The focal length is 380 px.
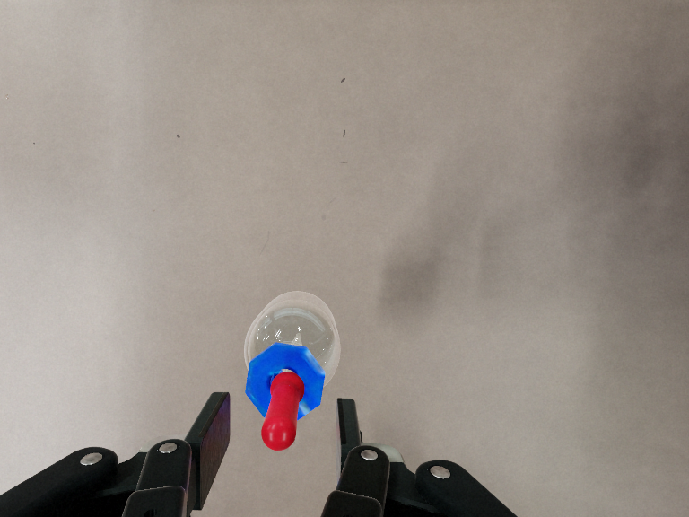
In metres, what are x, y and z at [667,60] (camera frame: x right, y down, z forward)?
(0.221, -0.137, 0.280)

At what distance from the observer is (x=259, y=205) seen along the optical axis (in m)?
0.268

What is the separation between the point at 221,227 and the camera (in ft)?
0.878

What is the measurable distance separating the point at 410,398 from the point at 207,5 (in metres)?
0.316

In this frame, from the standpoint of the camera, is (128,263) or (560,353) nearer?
(128,263)

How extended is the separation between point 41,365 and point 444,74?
362mm

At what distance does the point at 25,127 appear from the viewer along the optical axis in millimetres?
253

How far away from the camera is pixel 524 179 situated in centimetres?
28.0

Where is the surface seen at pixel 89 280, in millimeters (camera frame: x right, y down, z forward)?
(-188, 16, 264)

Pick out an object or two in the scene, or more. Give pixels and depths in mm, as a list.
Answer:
- clear bottle [314, 349]: 203 mm
- red rounded rod [290, 390]: 158 mm

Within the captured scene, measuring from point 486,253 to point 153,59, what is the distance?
27.3cm

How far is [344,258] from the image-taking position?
276mm

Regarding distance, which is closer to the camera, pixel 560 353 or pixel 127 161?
pixel 127 161

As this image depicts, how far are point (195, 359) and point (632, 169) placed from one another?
0.344 metres

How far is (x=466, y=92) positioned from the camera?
0.272 meters

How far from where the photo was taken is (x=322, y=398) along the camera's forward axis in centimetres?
28.3

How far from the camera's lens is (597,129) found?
280 mm
